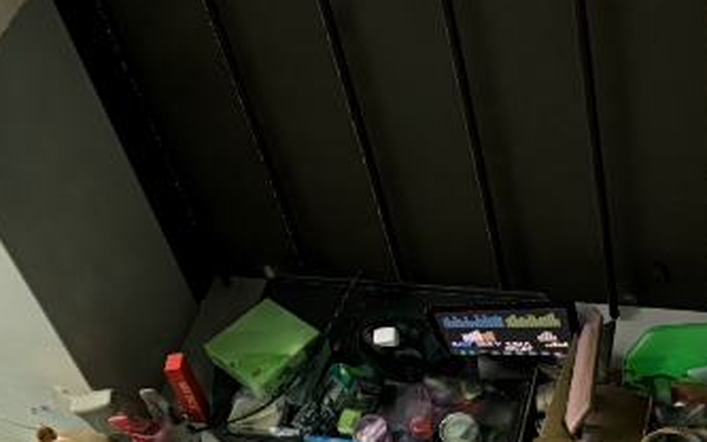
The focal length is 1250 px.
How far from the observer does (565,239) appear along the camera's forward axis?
132.5 cm

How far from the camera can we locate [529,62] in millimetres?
1166

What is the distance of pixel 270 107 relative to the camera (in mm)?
1308

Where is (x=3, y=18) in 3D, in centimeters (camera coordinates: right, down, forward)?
(-31.8, -18.4, 113.2)

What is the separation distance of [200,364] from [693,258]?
568mm

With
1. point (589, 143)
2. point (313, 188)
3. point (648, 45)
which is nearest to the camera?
point (648, 45)

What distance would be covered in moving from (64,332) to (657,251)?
24.15 inches

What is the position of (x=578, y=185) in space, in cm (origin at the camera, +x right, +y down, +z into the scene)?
(22.7, -3.5, 126.3)

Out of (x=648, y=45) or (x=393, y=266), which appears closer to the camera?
(x=648, y=45)

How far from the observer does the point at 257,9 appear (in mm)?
1215

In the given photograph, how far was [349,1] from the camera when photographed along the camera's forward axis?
1174 mm

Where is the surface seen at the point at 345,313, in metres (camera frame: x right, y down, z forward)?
(-0.010, 0.104, 1.394)

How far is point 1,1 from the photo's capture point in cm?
112.8

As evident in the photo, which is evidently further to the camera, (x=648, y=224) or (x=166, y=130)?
(x=166, y=130)

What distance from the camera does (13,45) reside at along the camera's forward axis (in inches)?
45.22

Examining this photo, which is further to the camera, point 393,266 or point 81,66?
point 393,266

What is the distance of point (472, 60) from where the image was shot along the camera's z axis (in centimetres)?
118.4

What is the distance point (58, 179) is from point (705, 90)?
619 millimetres

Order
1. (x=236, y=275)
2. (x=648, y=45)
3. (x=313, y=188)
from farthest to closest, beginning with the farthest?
1. (x=236, y=275)
2. (x=313, y=188)
3. (x=648, y=45)

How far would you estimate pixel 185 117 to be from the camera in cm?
135.8

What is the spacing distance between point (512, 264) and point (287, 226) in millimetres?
256

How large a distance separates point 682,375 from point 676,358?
18mm

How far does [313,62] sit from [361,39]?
0.214 ft
